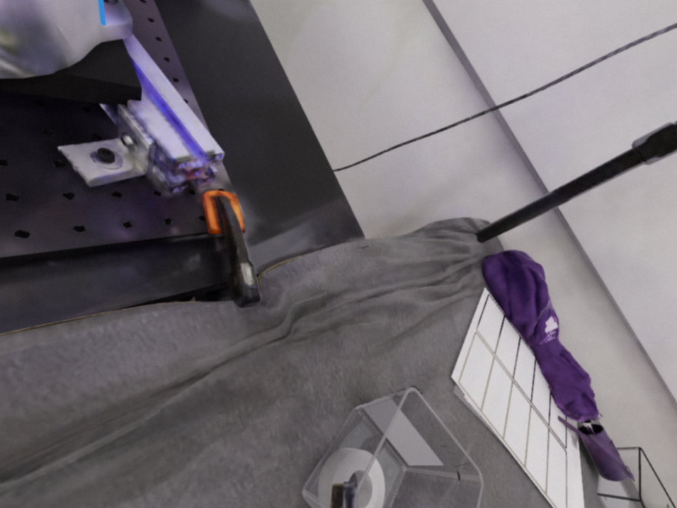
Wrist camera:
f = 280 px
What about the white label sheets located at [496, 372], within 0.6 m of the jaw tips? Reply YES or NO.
YES
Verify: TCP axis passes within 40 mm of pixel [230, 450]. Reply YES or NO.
NO
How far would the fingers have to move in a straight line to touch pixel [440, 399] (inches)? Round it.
Approximately 9 in.
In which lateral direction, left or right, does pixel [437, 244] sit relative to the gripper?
Going by the photo, right.
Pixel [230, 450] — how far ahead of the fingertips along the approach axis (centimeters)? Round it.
6 cm ahead.
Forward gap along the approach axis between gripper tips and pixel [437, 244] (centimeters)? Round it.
It's 31 cm.
